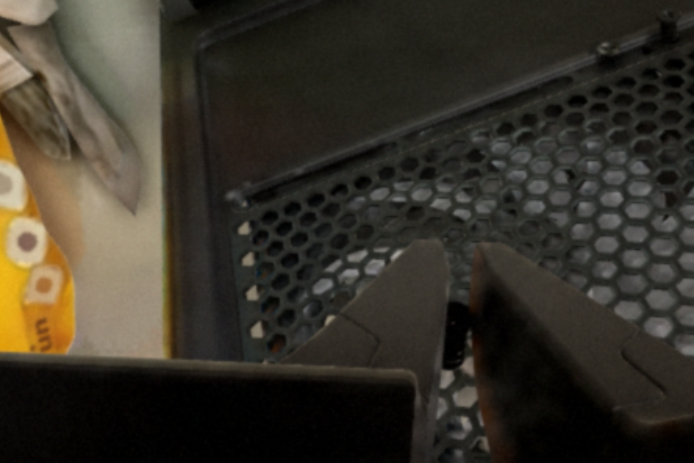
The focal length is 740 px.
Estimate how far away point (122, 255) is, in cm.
41.0
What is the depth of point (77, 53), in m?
0.324
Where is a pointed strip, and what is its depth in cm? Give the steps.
Position in the image: (107, 138)
Endpoints: (67, 125), (98, 104)
Size in pixels = √((98 - 67)² + (125 - 104)²) = 37 px
True size ≈ 1.7 cm
Distance = focal length × true size / size in pixels = 740 × 1.7 / 37 = 34.0 cm
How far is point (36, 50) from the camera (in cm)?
31.1
